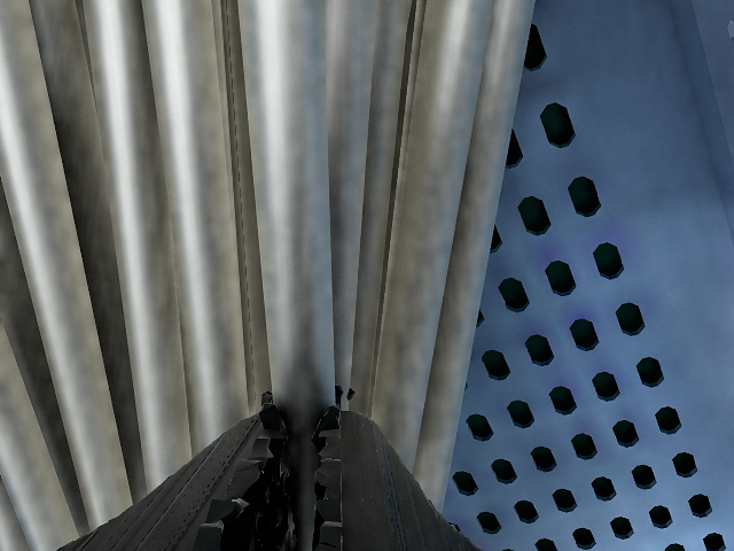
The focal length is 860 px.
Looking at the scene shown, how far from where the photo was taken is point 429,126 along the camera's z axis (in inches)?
3.15

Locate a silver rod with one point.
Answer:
(196, 80)

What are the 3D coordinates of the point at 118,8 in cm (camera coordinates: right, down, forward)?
(-2.2, -2.4, 7.6)

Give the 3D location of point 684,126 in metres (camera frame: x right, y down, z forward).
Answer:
(0.043, -0.020, 0.115)

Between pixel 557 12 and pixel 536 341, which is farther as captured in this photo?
pixel 536 341

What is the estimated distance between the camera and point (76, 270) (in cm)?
9.2

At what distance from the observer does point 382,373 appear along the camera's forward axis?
9.7 cm

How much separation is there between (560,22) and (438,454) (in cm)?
5.6

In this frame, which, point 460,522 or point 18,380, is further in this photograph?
point 460,522

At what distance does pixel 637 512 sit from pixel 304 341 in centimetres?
11.0

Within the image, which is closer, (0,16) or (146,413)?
(0,16)

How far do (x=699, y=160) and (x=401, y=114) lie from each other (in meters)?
0.05

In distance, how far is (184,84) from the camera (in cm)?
7.6

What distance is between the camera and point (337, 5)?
0.221 feet

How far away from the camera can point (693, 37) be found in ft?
0.34

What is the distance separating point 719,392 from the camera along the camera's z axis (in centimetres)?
14.3

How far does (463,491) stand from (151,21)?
111 mm

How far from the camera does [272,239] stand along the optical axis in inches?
2.70
